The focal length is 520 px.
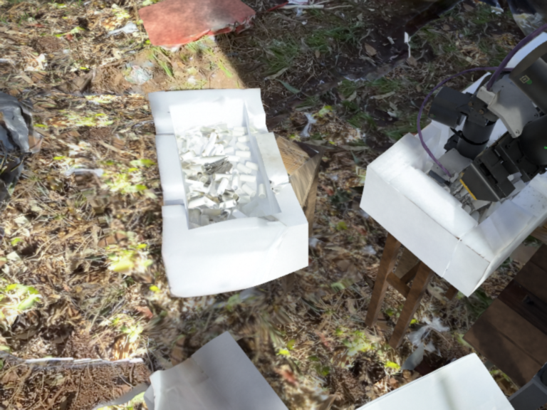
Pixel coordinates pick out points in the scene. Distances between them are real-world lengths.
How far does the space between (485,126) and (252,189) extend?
2.266ft

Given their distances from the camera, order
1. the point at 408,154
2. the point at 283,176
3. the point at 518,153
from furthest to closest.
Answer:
the point at 283,176 → the point at 408,154 → the point at 518,153

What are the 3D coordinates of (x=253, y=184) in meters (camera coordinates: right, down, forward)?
(-0.061, -0.061, 1.542)

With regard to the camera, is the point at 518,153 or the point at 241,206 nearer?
the point at 518,153

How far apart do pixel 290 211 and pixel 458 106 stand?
1.554 feet

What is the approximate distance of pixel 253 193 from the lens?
150.7 centimetres

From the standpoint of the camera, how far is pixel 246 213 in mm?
1457

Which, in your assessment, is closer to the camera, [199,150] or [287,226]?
[287,226]

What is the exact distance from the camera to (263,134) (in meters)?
1.540

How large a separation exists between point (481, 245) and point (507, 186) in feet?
1.088

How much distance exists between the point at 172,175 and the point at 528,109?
95.7cm

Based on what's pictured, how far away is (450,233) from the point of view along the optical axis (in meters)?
0.976

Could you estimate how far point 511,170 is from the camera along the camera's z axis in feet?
2.114

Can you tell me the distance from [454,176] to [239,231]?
504mm

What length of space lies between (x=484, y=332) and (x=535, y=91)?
813mm

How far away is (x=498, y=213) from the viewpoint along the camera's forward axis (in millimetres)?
999

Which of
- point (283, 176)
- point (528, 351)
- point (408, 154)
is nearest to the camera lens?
point (408, 154)

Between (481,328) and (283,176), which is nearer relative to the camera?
(481,328)

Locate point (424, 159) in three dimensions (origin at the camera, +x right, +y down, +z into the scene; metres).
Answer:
(0.327, -0.100, 1.119)

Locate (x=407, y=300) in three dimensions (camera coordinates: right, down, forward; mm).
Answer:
(404, 288, 1551)

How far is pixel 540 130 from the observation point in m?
0.612

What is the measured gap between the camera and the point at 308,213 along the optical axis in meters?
1.977

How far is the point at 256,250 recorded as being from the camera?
126.8 centimetres
